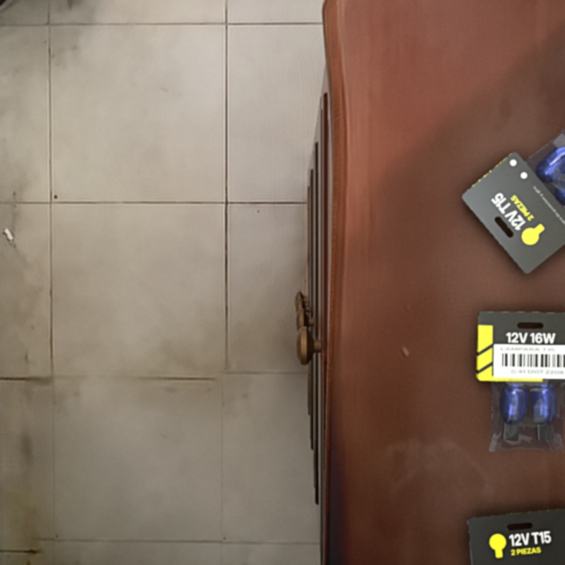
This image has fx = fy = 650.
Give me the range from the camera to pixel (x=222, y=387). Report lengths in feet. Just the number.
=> 4
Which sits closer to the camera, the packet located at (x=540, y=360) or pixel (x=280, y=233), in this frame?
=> packet located at (x=540, y=360)
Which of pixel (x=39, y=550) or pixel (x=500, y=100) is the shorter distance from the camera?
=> pixel (x=500, y=100)
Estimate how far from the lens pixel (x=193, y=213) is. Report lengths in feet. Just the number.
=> 4
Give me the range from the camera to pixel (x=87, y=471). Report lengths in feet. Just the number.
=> 4
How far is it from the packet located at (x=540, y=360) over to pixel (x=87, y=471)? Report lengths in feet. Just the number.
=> 4
